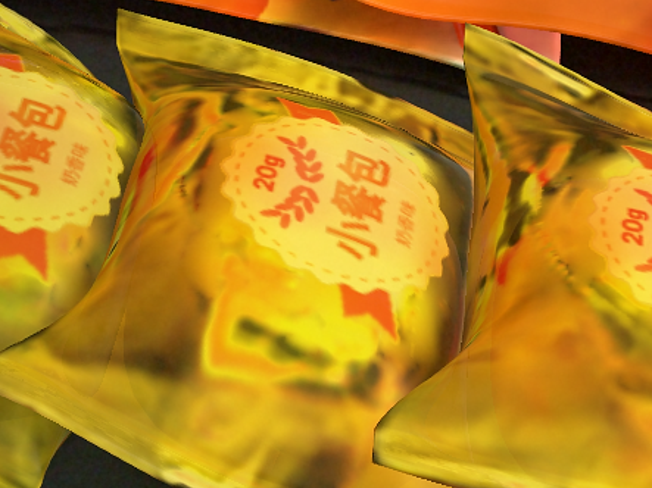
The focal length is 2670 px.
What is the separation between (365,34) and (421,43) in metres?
0.01

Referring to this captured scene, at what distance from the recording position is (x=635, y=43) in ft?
1.65

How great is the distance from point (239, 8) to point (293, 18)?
0.01 metres

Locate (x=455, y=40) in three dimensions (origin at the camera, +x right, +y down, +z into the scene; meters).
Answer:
(0.025, -0.039, 0.513)

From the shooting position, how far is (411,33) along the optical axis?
0.51 meters

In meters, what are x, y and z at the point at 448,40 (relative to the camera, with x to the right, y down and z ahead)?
(0.023, -0.039, 0.512)

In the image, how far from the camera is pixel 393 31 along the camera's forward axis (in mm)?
512

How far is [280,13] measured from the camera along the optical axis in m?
0.51

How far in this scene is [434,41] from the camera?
1.679ft

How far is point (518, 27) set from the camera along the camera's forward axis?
50.1cm

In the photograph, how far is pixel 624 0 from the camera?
50.6cm

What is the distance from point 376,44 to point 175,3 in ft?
0.13

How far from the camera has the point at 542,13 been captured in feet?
1.65
